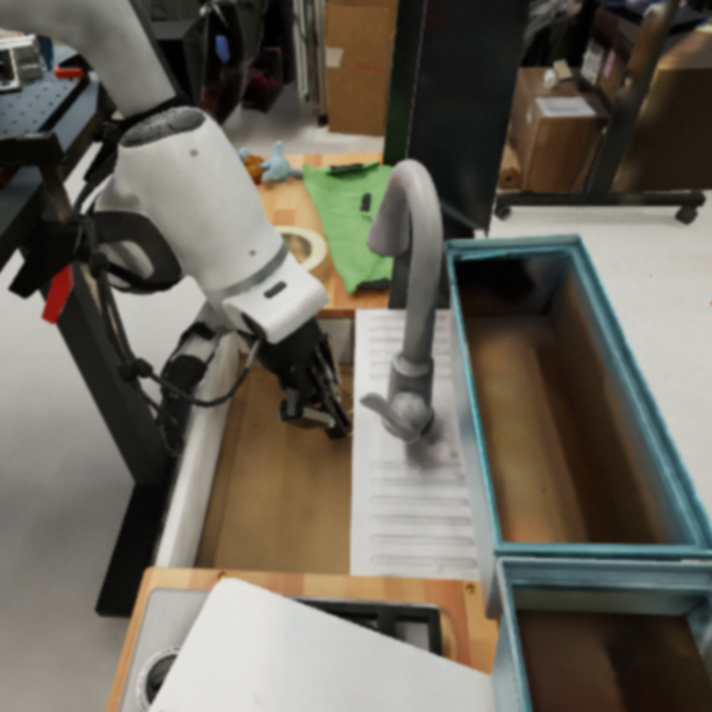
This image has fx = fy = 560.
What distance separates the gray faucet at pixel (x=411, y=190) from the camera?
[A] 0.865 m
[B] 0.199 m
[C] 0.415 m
C
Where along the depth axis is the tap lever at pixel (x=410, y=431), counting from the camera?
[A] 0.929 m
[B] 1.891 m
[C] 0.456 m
C
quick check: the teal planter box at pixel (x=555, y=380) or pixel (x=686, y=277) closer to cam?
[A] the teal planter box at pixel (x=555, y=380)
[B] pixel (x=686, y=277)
A
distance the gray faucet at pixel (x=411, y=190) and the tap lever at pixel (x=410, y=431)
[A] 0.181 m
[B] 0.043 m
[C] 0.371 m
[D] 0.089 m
A
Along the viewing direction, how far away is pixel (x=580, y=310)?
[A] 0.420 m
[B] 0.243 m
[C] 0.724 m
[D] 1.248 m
A
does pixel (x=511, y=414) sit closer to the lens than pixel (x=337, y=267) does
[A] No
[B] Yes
B
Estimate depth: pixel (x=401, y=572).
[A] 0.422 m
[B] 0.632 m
A
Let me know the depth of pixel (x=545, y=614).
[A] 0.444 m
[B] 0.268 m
B
